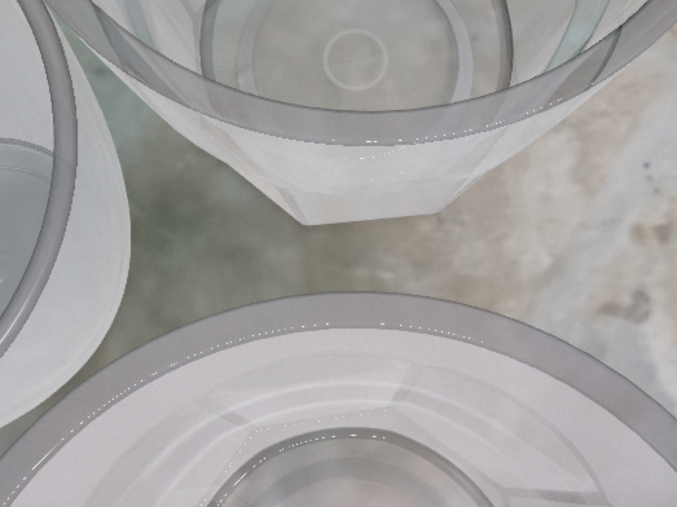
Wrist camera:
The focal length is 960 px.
Prompt: Estimate how far from the lens pixel (130, 127) is. Measure in centimetres. Roughly is fine. Spell it out.
Response: eighteen centimetres

Prompt: How far is pixel (653, 348) from me, looking through this camera? Measure in centimetres. Roughly is fine. Spell it out.
Response: eighteen centimetres

Prompt: What depth does the camera see pixel (159, 322) at? Measure in centimetres. Roughly is fine. Spell it out.
Response: eighteen centimetres

Prompt: Camera distance of pixel (25, 419)? Measure in centimetres. Roughly is fine. Spell it out.
Response: eighteen centimetres

Prompt: depth of pixel (312, 289)
Measure in centimetres. Roughly is fine. Spell it out.
Response: eighteen centimetres

Prompt: If I'm looking through this camera, how far away is pixel (539, 303)? Measure in centimetres. Roughly is fine. Spell it out.
Response: eighteen centimetres

Prompt: Camera distance of pixel (484, 239)? Measure in centimetres. Roughly is fine. Spell it out.
Response: eighteen centimetres

Prompt: Judging from the image, how far is pixel (25, 419) from pixel (539, 303)? Measure in centimetres. Roughly is fine. Spell it out.
Response: ten centimetres

